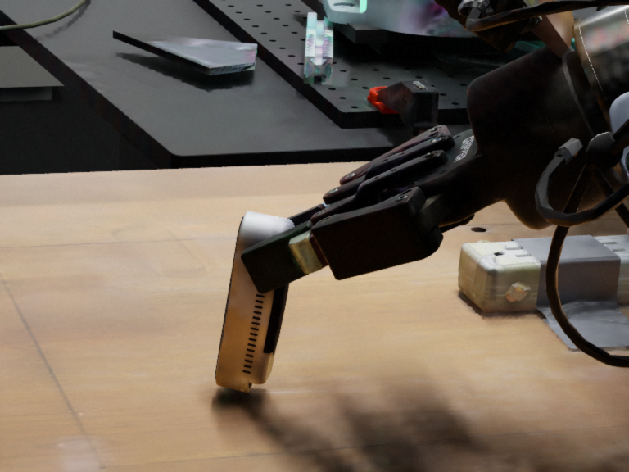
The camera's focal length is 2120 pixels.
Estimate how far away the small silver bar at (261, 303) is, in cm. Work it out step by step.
Real span ≈ 2.8 cm
Edge pixels: (226, 298), (284, 307)
Span in the image = √((284 − 226)² + (307 − 298)²) = 59 px
Distance = focal length × real span ÷ span in the image = 2120 × 2.8 ÷ 59 = 100.6 cm
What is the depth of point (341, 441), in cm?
97.3
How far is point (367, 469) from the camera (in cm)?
94.4
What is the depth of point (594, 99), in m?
0.92
